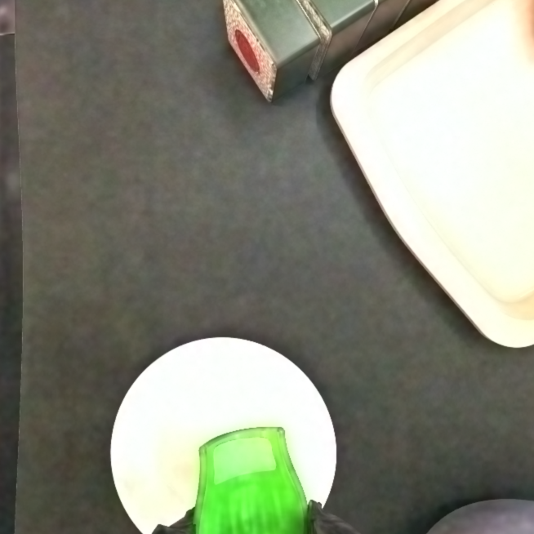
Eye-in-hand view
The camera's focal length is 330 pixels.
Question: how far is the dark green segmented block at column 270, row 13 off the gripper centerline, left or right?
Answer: 0.5 cm right

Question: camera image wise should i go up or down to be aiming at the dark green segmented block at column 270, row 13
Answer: up

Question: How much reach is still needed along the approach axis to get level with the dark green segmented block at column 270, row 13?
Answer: approx. 1.5 cm

